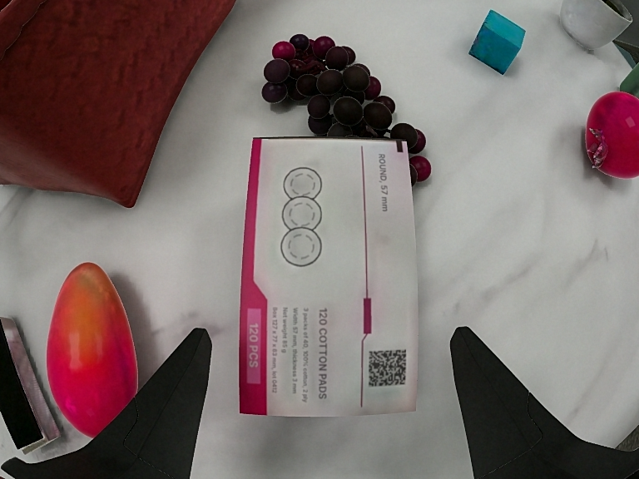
Q1. What's the distance to the white paper box at [334, 194] from the camera position? Use cm. Reply in plain English.
A1. Roughly 14.0cm.

Q2. what depth is the blue cube at [506, 34] at
Use cm. Reply in plain English.
A2. Around 20.5cm.

Q3. Which would the camera see as farther away: the surface at [423, 234] or the surface at [375, 368]? Reply in plain English.
A3. The more distant is the surface at [423, 234].

Q4. Do you think the surface at [215, 429] or the surface at [407, 350] is closer to the camera? Reply in plain English.
A4. The surface at [407, 350].

Q5. How far does the camera sit from the surface at [426, 369]? Use cm. Reply in plain English.
A5. It's about 18.1cm away.

Q6. Can you tell how far the surface at [587, 424] is from the camera? Use cm. Reply in plain English.
A6. Roughly 16.4cm from the viewpoint.

Q7. Depth of the surface at [154, 41] from the viewer? Use cm. Reply in plain English.
A7. Looks like 16.7cm.

